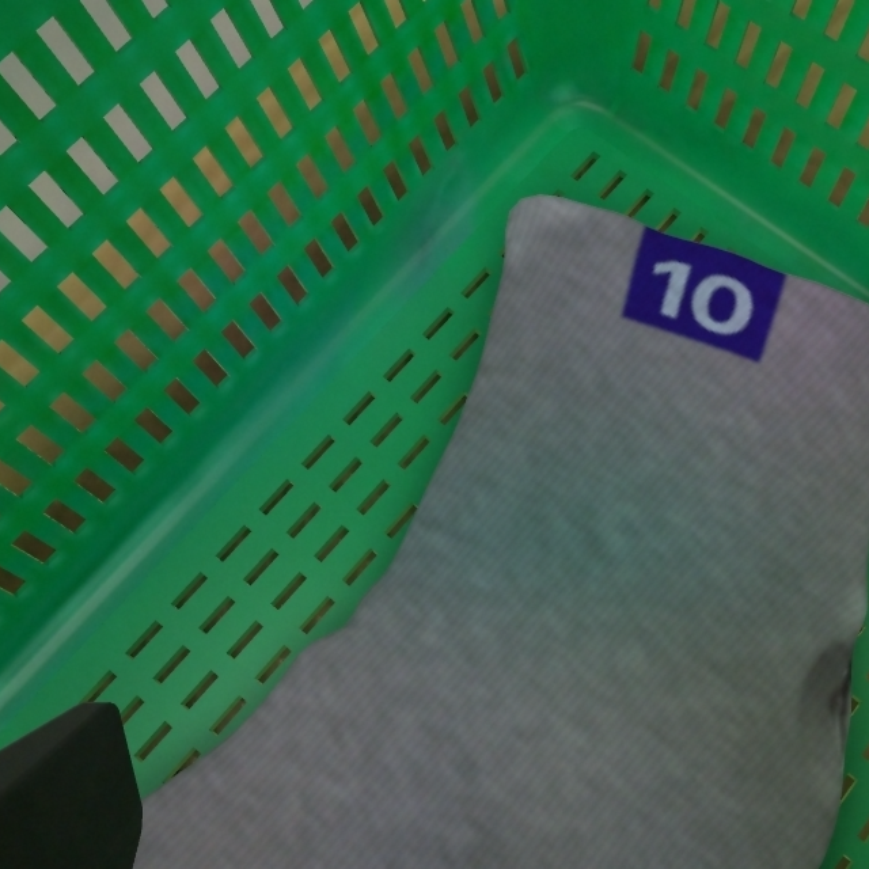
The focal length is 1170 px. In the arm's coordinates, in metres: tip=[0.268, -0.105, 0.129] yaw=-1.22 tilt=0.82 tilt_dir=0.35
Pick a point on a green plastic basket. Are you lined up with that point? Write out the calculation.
Green plastic basket: pixel (793, 222)
Going straight down, the gripper lands at: (633, 794)
Offset right in the picture ≈ 0.037 m
Offset up in the picture ≈ 0.119 m
Picture right, in the arm's axes = (cos(yaw), sin(yaw)) = (cos(-1.22), sin(-1.22)) = (0.344, -0.939)
Picture up, in the arm's axes = (-sin(yaw), cos(yaw)) = (0.939, 0.344)
Move = offset right × picture right + offset up × picture up = 0.037 × (0.344, -0.939) + 0.119 × (0.939, 0.344) = (0.124, 0.006) m
New position = tip + move = (0.268, -0.105) + (0.124, 0.006) = (0.392, -0.099) m
Distance to move = √(0.124² + 0.006²) = 0.124 m
Lined up (within 0.02 m)? 0.124 ≥ 0.02, so no
